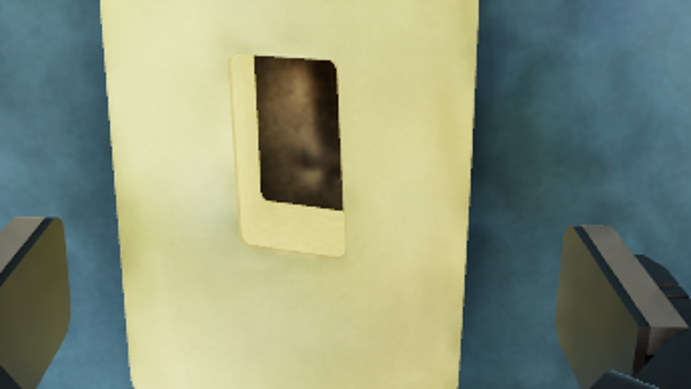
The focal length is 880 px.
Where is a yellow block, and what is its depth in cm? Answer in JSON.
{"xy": [257, 233], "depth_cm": 17.9}
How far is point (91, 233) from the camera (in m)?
0.205
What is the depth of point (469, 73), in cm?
16.1
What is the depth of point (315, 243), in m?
0.178
